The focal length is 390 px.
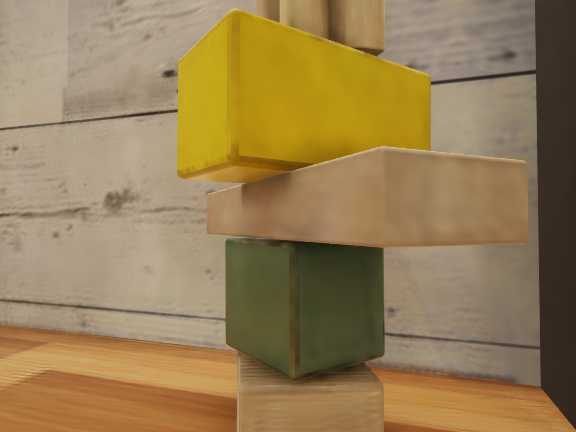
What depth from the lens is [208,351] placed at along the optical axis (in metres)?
0.186

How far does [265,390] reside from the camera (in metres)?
0.079

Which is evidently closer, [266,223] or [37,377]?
[266,223]

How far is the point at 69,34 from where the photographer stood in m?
0.218

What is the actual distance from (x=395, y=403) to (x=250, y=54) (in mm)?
123

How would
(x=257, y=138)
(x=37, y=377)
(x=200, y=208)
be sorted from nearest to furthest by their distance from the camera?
(x=257, y=138)
(x=37, y=377)
(x=200, y=208)

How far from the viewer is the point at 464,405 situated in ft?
0.452

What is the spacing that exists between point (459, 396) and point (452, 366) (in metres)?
0.020

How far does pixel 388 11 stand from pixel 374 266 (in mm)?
131

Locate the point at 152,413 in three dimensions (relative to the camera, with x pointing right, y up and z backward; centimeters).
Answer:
(-4.4, -6.4, -12.3)

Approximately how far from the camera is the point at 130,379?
0.150 meters

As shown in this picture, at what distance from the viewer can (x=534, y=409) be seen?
137 mm

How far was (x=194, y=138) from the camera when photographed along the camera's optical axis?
0.082 m

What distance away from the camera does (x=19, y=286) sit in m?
0.222

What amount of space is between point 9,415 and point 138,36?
185 millimetres

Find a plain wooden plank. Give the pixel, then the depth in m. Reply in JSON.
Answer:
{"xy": [440, 215], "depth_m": 0.057}

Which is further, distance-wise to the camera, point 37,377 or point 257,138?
point 37,377

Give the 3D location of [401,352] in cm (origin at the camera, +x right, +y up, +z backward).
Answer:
(4.8, -5.8, -16.9)
